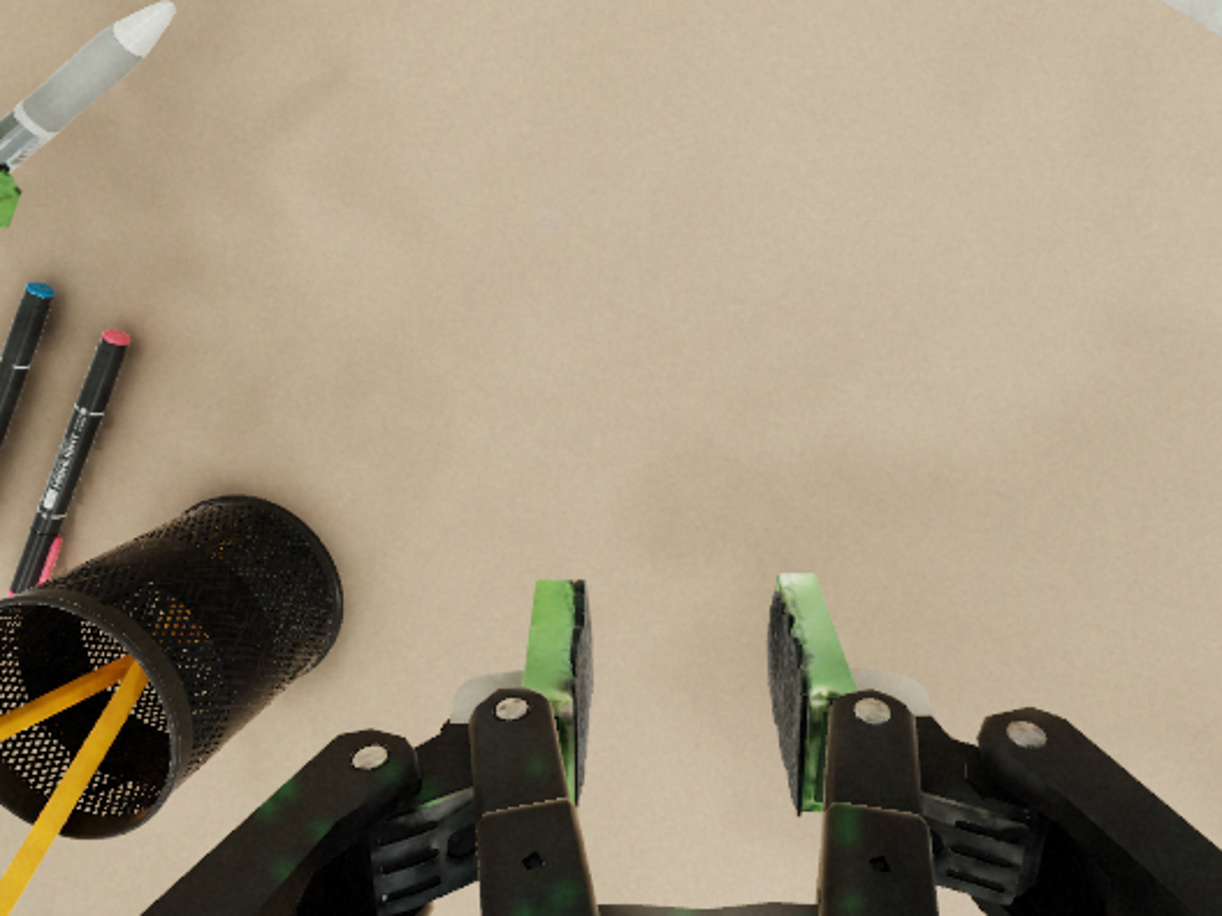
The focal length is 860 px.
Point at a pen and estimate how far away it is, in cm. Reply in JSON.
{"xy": [131, 47], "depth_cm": 22.4}
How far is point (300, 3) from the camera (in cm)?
30.1
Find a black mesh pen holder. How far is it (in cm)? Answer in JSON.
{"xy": [267, 636], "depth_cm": 30.3}
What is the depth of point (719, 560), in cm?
31.9
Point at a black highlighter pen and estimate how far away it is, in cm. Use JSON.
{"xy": [86, 425], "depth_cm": 34.3}
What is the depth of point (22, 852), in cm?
26.0
